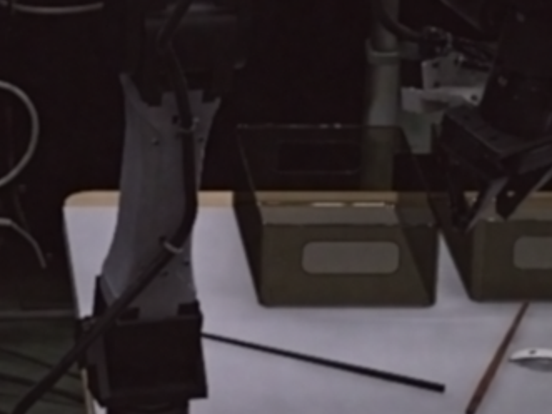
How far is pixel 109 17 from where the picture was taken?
2.493 meters

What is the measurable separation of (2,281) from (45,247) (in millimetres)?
86

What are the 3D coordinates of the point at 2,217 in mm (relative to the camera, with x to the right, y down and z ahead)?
(-312, 12, 4076)

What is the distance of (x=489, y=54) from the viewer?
2.868 metres

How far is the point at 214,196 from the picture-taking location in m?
3.324

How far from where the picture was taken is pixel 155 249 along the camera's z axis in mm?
2566

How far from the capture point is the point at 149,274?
2549mm

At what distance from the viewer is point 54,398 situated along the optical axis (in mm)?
4407

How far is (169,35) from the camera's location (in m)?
2.415

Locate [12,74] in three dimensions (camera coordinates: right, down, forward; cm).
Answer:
(-34.4, -17.3, 466.5)

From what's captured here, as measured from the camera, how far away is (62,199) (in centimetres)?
467.4

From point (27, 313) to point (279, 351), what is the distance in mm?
1755
